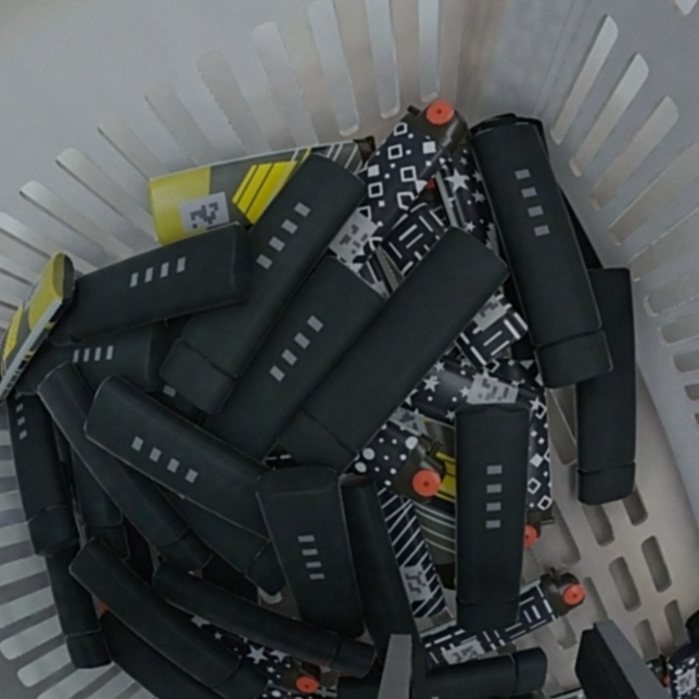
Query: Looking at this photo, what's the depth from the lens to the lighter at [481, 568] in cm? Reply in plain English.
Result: That's 12.4 cm.
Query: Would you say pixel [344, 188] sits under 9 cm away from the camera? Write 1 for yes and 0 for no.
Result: 0
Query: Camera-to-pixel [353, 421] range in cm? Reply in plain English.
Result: Close to 12.1 cm.
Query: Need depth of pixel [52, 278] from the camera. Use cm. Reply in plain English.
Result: I'd say 11.9 cm.
